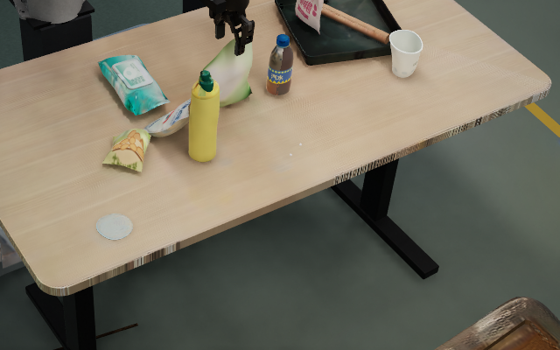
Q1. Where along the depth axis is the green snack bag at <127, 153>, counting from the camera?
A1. 235cm

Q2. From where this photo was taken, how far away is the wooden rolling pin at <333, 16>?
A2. 281cm

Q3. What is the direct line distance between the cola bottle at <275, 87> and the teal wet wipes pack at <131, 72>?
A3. 34cm

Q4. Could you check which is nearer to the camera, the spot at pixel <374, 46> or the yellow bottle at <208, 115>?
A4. The yellow bottle at <208, 115>

